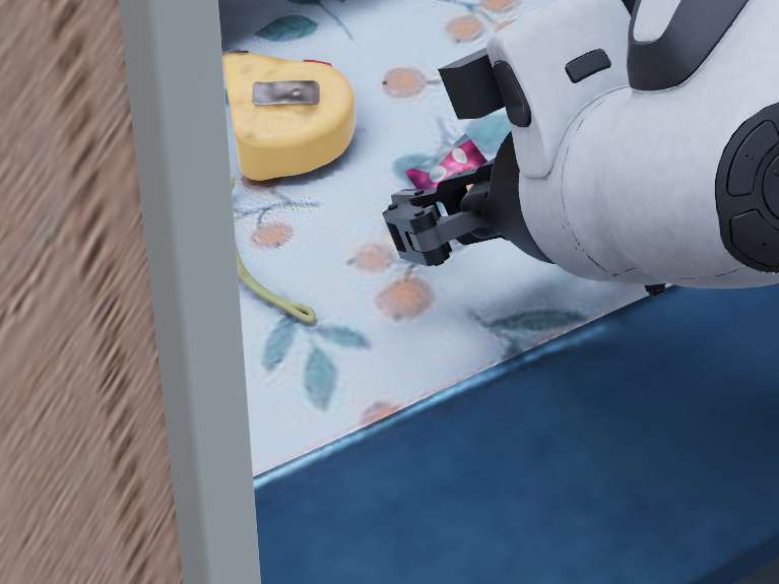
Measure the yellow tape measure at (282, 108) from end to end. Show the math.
Real size ≈ 6.6 cm
Edges: (231, 117), (354, 97)
Size in the image = sqrt((354 - 231)^2 + (117 - 97)^2) = 125 px
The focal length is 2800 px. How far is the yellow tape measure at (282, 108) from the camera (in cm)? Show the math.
Distance = focal length * real size / size in the image = 2800 * 6.6 / 125 = 147.8 cm
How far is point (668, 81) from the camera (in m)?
1.17
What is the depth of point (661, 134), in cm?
115.4
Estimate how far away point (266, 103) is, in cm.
147.0
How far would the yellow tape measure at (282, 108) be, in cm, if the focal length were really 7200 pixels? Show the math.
Distance = focal length * real size / size in the image = 7200 * 6.6 / 125 = 380.2 cm
